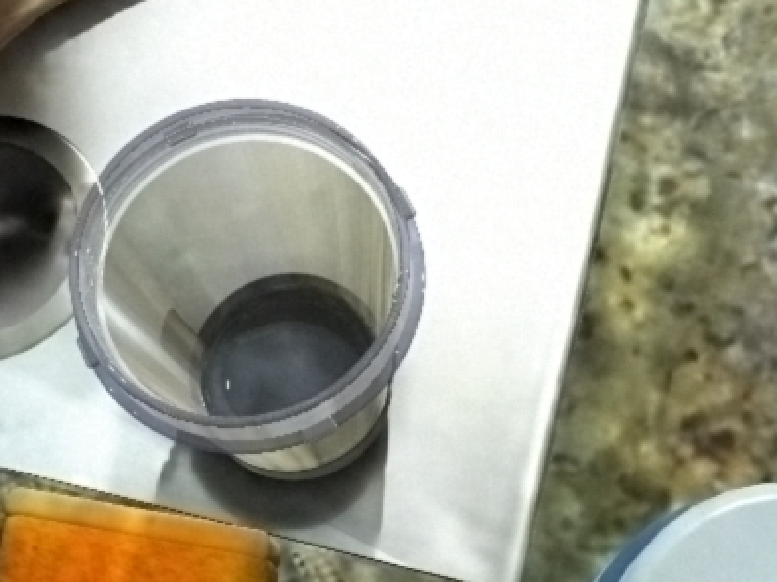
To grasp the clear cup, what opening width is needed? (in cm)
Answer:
10.3 cm
